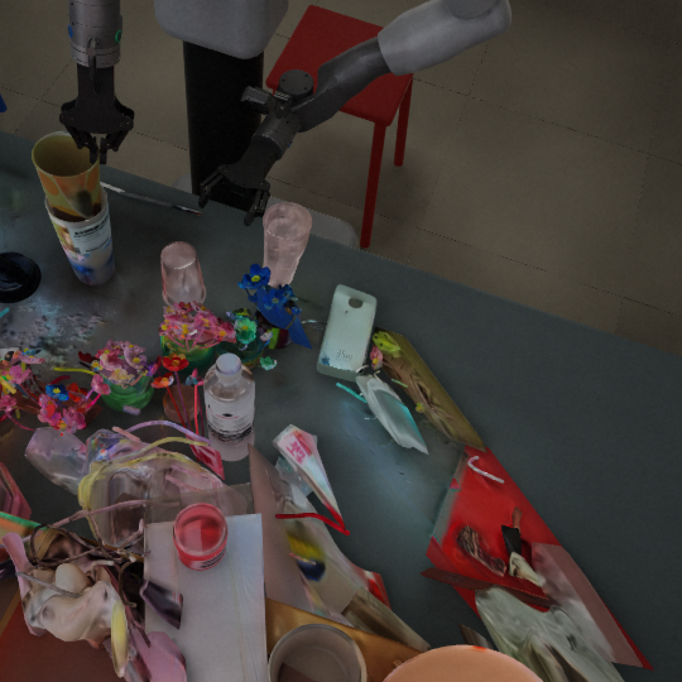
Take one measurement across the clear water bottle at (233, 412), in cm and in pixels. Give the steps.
Physical span ≈ 6.2 cm
Edges: (206, 412), (254, 412)
Apparent span = 254 − 206 = 48 px
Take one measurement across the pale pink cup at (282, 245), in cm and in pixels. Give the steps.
Physical span ≈ 6.2 cm
Edges: (264, 245), (306, 245)
Apparent span = 306 − 264 = 42 px
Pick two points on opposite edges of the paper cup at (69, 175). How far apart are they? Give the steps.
Physical span ≈ 7.6 cm
Edges: (39, 177), (99, 175)
Apparent span = √((99 − 39)² + (177 − 175)²) = 60 px
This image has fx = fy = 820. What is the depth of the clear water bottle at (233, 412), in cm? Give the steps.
Distance from the camera = focal length × physical span ÷ apparent span = 820 × 6.2 ÷ 48 = 105.9 cm
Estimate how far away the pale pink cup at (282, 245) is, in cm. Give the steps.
Distance from the camera = focal length × physical span ÷ apparent span = 820 × 6.2 ÷ 42 = 121.0 cm
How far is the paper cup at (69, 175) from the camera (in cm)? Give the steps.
Distance from the camera = focal length × physical span ÷ apparent span = 820 × 7.6 ÷ 60 = 103.9 cm
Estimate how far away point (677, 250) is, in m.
2.415
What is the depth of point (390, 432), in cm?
116.5
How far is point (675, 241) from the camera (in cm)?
243.2
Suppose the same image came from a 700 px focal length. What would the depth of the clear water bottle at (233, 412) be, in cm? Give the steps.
Distance from the camera = focal length × physical span ÷ apparent span = 700 × 6.2 ÷ 48 = 90.4 cm
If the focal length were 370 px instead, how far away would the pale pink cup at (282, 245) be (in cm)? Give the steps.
Distance from the camera = focal length × physical span ÷ apparent span = 370 × 6.2 ÷ 42 = 54.6 cm
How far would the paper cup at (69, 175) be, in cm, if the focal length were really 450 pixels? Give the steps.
Distance from the camera = focal length × physical span ÷ apparent span = 450 × 7.6 ÷ 60 = 57.0 cm
